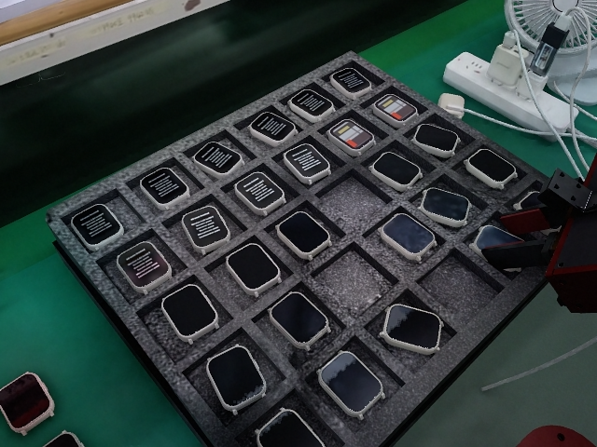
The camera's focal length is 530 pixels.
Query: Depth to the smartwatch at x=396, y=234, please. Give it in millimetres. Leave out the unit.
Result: 519
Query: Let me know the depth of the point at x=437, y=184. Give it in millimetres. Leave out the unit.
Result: 577
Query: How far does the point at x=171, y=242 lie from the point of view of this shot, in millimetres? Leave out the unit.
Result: 504
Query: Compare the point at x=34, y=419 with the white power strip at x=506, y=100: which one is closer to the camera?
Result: point at x=34, y=419
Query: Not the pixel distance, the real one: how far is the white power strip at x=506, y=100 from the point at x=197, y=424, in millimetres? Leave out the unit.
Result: 574
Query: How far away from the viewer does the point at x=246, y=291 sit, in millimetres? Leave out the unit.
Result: 480
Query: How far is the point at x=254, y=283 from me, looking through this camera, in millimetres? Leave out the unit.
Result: 480
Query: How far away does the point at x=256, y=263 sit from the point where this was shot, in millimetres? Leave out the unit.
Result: 493
